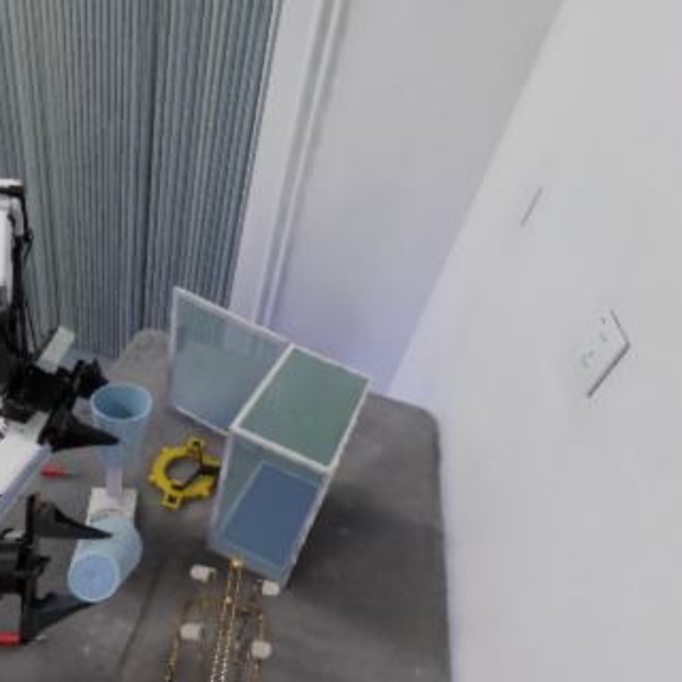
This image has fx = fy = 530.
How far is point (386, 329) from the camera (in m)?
1.961
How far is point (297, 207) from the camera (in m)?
1.735
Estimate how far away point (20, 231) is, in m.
0.845
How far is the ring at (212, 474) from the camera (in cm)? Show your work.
Actual span: about 11.9 cm
Edge pixels: (156, 483), (214, 460)
Span in pixels = sqrt((214 - 156)^2 + (483 - 460)^2) = 62 px
Distance = focal length * actual span / span in pixels = 530 * 11.9 / 62 = 101.7 cm
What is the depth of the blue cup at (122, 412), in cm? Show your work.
Actual span: about 12.1 cm
Edge pixels: (122, 383), (122, 466)
Span in pixels = 466 - 383 = 83 px
Distance = focal length * actual span / span in pixels = 530 * 12.1 / 83 = 77.3 cm
